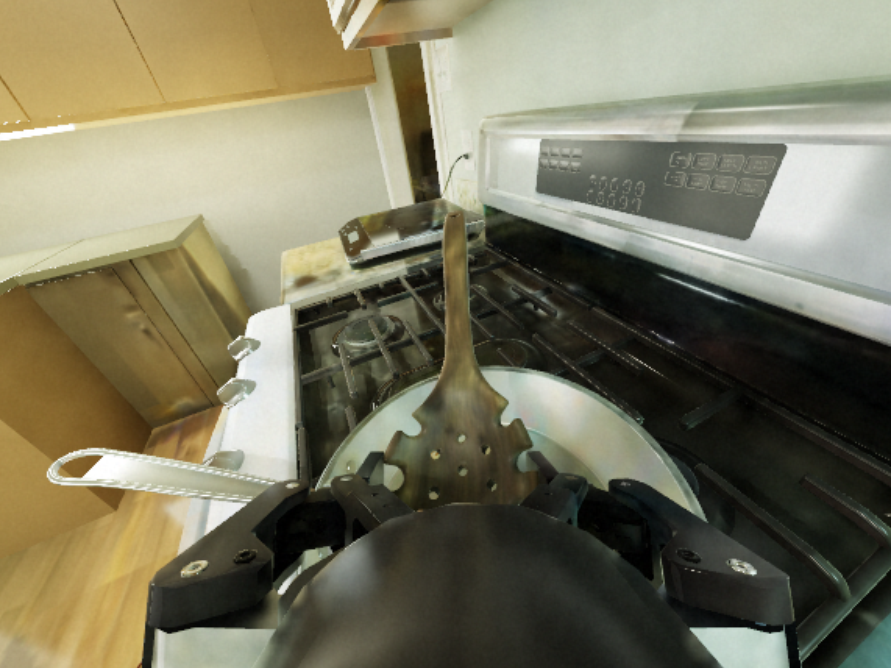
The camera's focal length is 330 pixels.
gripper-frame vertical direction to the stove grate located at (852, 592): down
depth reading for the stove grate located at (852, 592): 21.4 cm
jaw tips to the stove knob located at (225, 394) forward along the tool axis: 27.6 cm
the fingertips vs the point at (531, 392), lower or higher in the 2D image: lower
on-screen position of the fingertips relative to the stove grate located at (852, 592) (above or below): above
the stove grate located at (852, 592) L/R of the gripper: right
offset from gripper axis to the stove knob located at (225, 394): left: 30.8 cm and up: 0.4 cm
